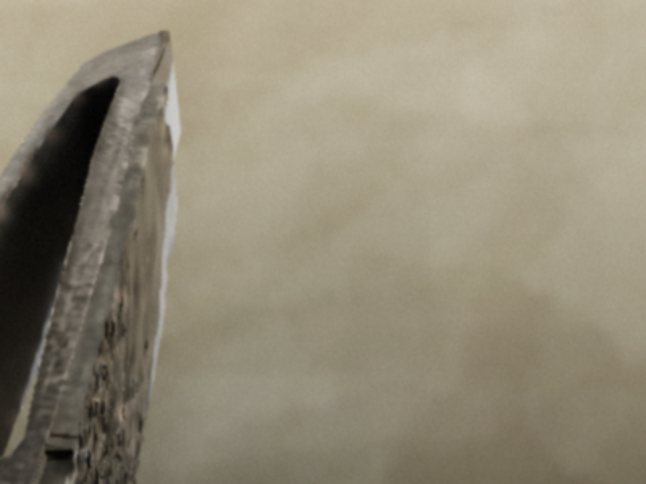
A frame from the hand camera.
<question>Say whether pixel 225,287 is located less than 8 centimetres from the camera that shot this. Return a boolean.</question>
<answer>False</answer>
<question>Say whether pixel 286,237 is located less than 9.2 centimetres from the camera that shot this. Return a boolean.</question>
<answer>False</answer>
<question>Say whether pixel 440,323 is located less than 30 centimetres from the camera that shot this. Return a boolean.</question>
<answer>True</answer>
<question>Say whether pixel 483,360 is located less than 22 centimetres from the camera that shot this. Return a boolean.</question>
<answer>True</answer>
